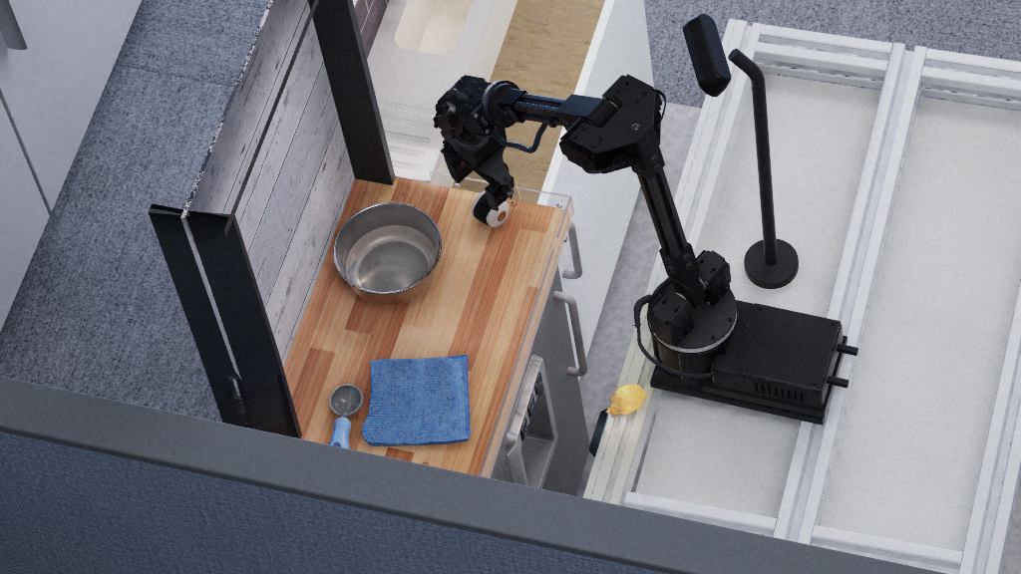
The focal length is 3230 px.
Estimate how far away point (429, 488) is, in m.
3.142
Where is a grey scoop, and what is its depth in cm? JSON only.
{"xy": [343, 399], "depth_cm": 347.9}
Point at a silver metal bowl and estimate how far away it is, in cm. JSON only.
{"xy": [410, 250], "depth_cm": 357.7}
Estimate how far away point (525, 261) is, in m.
3.554
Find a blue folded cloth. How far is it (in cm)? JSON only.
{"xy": [438, 409], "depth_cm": 345.8}
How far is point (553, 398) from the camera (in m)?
3.777
